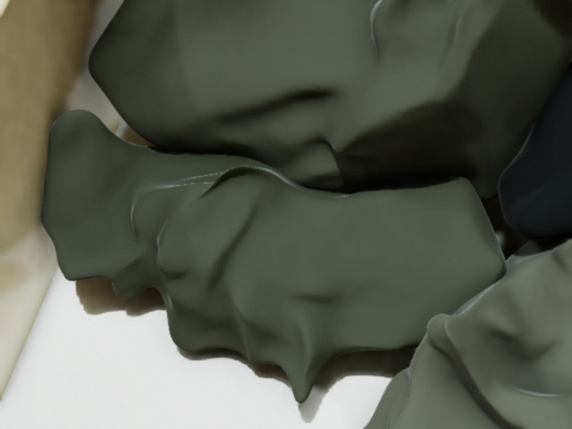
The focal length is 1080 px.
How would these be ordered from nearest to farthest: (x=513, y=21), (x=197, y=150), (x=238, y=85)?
(x=513, y=21)
(x=238, y=85)
(x=197, y=150)

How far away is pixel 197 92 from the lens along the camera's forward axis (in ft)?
1.50

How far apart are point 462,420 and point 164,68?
193 mm

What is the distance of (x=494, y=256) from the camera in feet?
1.41

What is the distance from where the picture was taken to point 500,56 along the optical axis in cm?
41.8

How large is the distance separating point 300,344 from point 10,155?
0.14 m

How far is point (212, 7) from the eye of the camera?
18.07 inches

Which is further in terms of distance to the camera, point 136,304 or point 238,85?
point 136,304

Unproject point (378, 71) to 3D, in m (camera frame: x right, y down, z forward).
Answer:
(0.036, -0.055, 0.414)

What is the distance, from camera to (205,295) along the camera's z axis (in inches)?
17.38

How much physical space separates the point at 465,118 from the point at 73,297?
198mm

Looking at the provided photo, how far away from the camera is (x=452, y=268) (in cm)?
43.1

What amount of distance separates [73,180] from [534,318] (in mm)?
204

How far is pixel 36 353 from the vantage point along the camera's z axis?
477 mm

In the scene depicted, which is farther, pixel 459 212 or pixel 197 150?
pixel 197 150

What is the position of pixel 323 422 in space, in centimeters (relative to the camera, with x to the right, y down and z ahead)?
(1.6, 8.7, 45.0)

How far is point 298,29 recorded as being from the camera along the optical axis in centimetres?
44.2

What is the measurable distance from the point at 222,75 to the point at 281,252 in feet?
0.26

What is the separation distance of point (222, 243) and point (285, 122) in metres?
0.06

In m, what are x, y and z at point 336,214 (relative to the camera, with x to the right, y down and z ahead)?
(0.021, 0.000, 0.443)

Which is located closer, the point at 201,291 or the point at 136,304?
the point at 201,291

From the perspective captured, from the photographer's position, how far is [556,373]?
41.8 centimetres

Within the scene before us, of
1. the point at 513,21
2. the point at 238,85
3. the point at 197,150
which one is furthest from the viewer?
the point at 197,150
